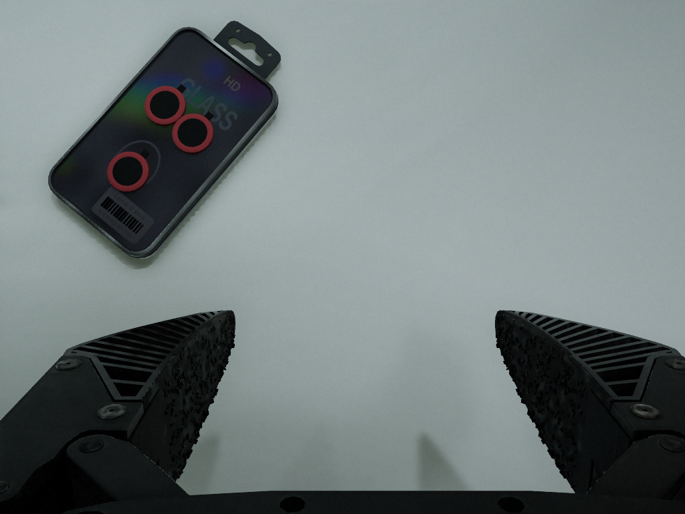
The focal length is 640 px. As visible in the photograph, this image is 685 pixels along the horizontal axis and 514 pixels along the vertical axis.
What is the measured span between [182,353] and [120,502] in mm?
75

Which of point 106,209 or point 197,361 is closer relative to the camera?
point 197,361

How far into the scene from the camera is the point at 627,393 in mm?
130

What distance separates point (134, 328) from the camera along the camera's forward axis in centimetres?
16.1

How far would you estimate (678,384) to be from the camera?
129mm

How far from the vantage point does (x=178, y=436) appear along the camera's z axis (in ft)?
0.473

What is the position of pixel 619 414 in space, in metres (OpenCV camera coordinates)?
(0.051, 0.029, 0.119)

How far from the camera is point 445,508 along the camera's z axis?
7.1 cm

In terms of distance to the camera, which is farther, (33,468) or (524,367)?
(524,367)

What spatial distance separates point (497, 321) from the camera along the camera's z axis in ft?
0.604

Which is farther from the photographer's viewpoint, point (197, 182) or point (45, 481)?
point (197, 182)

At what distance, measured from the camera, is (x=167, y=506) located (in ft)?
0.235

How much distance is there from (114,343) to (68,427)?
43 millimetres

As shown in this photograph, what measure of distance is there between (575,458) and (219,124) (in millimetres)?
191

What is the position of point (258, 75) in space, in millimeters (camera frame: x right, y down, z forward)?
(-35, -76, 269)

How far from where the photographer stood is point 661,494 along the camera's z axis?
95mm

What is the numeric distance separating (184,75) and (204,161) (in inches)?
1.53
